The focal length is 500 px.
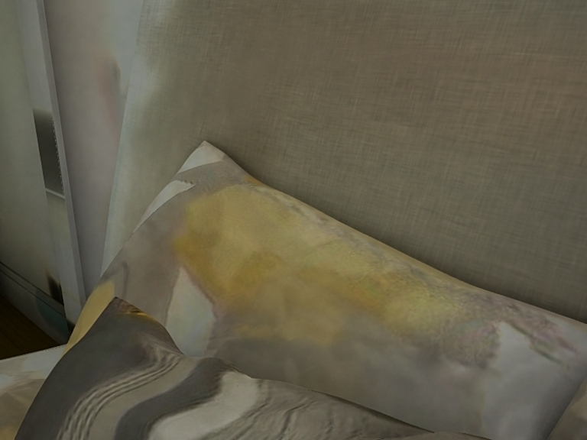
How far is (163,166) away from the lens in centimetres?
87.8

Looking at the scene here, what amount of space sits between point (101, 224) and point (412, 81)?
1169 mm

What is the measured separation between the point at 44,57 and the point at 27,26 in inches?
4.36

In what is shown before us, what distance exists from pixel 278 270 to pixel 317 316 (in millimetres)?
74

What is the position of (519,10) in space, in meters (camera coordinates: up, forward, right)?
(0.214, 0.508, 0.231)

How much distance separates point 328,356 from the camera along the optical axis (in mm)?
453

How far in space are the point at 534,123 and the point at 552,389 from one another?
25.3 centimetres

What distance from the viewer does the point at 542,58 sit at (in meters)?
0.49

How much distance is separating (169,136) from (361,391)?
0.60m

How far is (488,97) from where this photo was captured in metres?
0.53

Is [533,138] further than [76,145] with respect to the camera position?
No

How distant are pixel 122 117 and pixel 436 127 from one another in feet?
3.07

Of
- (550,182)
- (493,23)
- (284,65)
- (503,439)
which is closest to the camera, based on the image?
(503,439)

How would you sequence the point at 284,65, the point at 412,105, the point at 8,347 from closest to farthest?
1. the point at 412,105
2. the point at 284,65
3. the point at 8,347

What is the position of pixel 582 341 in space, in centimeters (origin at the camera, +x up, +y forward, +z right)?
(-10.2, 41.8, 24.2)

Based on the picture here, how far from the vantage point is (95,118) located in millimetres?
1353

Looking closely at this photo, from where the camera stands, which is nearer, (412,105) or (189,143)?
(412,105)

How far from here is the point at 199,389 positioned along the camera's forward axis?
0.35 m

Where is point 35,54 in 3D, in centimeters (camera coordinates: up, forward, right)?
(47.7, 143.4, -74.4)

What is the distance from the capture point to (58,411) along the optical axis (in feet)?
1.17

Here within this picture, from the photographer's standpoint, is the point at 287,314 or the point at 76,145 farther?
the point at 76,145

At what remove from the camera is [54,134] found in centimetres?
148.4

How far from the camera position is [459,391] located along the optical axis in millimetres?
403
